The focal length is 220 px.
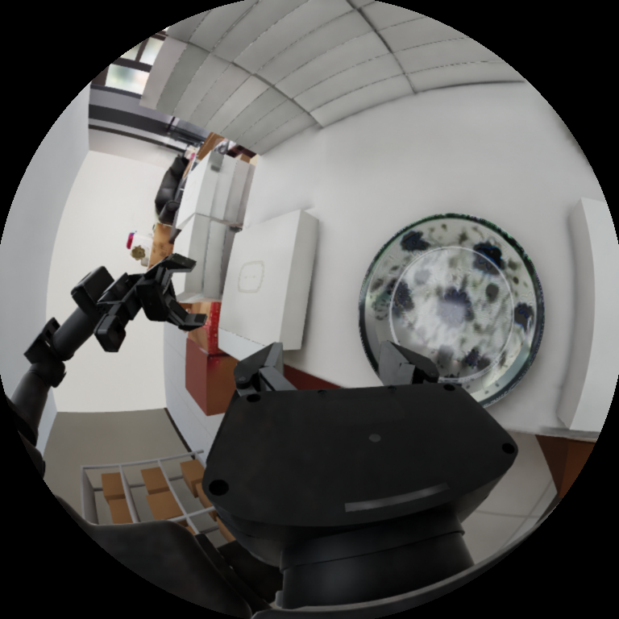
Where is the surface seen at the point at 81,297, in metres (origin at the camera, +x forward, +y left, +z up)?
(0.267, 0.461, 0.024)

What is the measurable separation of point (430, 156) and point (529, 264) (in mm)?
178

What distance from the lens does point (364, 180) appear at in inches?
10.23

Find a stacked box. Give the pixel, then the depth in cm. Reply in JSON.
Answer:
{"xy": [280, 65], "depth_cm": 17.9}

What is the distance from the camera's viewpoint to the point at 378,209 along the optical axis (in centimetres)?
24.6

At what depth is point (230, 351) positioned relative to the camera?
1.214 feet

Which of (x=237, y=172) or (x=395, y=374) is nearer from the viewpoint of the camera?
(x=395, y=374)

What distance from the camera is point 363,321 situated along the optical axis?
22.2 centimetres

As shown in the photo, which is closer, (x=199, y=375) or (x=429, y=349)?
(x=429, y=349)

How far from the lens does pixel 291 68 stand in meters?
0.185

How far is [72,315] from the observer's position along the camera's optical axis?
279 millimetres

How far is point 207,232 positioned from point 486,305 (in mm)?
554

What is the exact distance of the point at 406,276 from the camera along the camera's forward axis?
0.705 ft

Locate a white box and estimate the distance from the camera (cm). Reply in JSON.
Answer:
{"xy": [277, 288], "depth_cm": 28.9}

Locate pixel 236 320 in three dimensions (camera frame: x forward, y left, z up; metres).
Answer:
(0.355, 0.124, -0.018)

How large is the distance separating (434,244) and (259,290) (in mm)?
241

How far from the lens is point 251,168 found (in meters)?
0.547

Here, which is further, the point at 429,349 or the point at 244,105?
the point at 244,105

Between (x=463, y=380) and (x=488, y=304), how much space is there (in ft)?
0.248
